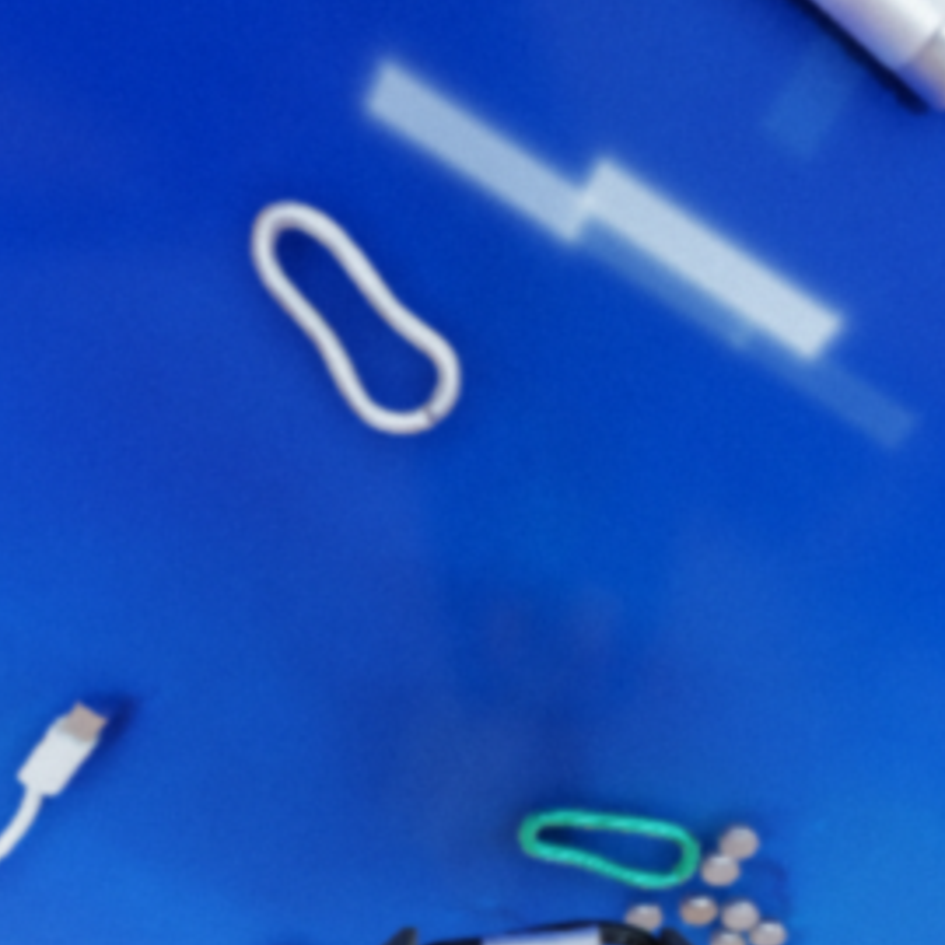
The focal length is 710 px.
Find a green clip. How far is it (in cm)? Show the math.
Pixel: (694, 852)
Edges: (525, 821), (696, 864)
Size in pixels = √((696 − 525)² + (864 − 821)²) = 176 px
Physical size ≈ 4.3 cm
Depth = focal length × physical size ÷ size in pixels = 710 × 4.3 ÷ 176 = 17.3 cm
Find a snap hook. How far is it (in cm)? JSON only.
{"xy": [383, 421], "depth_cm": 13.0}
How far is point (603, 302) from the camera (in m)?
0.126
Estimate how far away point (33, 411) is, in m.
0.135
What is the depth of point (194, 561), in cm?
14.7
